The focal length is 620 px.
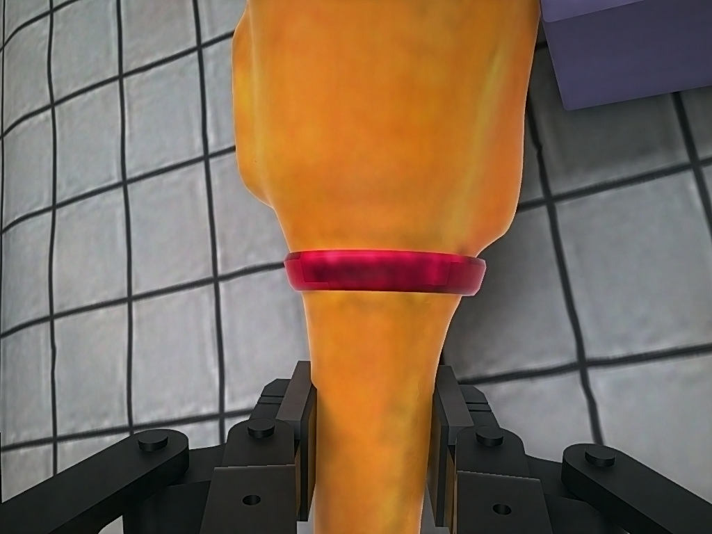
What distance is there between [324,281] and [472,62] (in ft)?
0.170

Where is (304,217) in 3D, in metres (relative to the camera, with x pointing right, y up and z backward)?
(-0.010, 0.010, -0.126)

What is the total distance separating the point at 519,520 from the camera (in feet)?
0.265

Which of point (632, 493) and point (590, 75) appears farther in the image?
point (590, 75)

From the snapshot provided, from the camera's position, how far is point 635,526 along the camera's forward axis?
0.305ft

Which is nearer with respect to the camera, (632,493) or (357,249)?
(632,493)

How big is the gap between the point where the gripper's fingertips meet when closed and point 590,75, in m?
0.099

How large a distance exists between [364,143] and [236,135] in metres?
0.042

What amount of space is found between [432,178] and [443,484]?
6.1 cm

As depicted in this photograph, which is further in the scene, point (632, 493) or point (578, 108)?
point (578, 108)

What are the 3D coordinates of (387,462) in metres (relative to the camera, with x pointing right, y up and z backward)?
(0.007, -0.040, -0.127)

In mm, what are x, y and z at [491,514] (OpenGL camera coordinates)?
(18, -33, -82)

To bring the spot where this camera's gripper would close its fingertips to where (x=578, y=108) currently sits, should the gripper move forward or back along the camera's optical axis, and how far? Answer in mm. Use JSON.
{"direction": "forward", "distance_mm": 19}

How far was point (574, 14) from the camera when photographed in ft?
0.429

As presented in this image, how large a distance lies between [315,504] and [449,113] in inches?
3.55

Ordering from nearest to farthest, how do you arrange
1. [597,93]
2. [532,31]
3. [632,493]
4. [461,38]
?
[632,493]
[461,38]
[532,31]
[597,93]

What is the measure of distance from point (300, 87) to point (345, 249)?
0.106 ft

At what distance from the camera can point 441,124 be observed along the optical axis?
119mm

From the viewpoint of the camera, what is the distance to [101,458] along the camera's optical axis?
10.3 centimetres

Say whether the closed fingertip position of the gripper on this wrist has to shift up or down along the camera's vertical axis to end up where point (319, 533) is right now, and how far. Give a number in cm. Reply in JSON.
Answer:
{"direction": "down", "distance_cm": 2.3}

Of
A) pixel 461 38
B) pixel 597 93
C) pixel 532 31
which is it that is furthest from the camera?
pixel 597 93

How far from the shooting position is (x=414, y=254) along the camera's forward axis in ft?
0.398

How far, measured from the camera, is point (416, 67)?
0.378 feet

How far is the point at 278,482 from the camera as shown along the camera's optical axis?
0.290 feet

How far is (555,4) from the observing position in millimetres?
133

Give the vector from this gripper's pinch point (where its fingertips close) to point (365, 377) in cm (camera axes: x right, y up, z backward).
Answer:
(-0.2, 1.3, 2.6)
